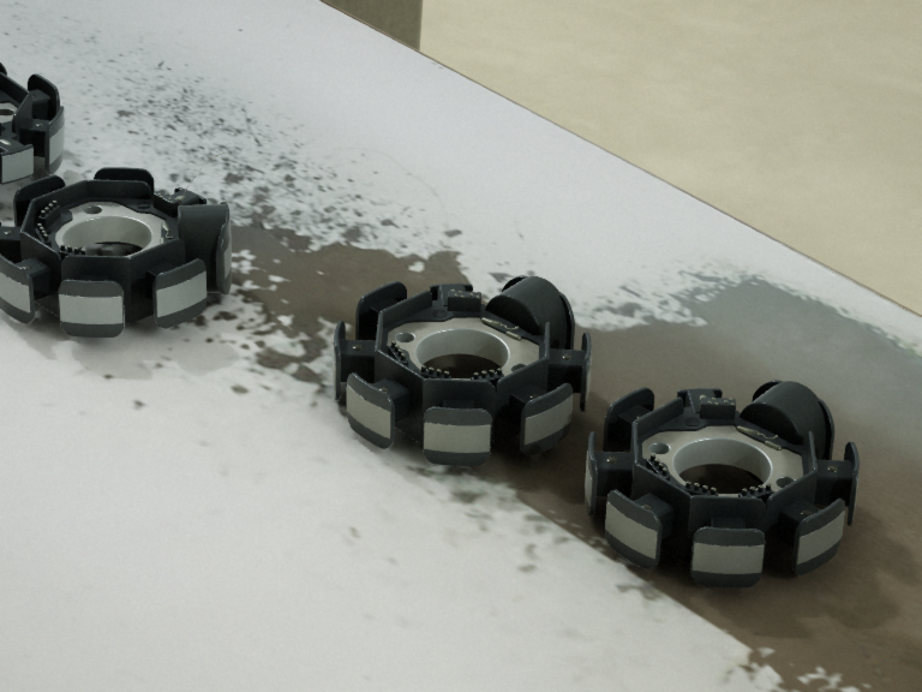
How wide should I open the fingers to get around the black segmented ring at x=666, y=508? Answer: 8.5 cm.
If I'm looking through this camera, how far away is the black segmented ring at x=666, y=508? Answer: 90.5 cm.
